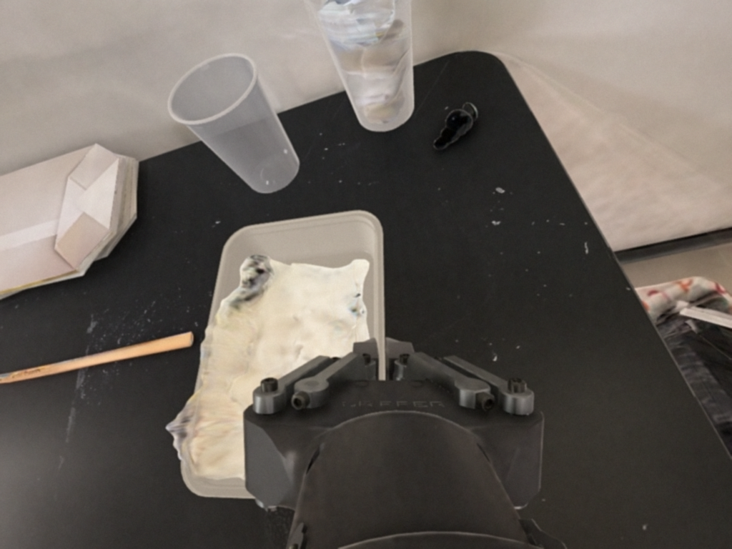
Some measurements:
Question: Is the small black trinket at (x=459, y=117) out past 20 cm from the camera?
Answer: Yes

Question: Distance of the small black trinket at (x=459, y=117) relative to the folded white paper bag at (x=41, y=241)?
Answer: About 47.2 cm

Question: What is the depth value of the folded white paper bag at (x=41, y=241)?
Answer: About 41.6 cm

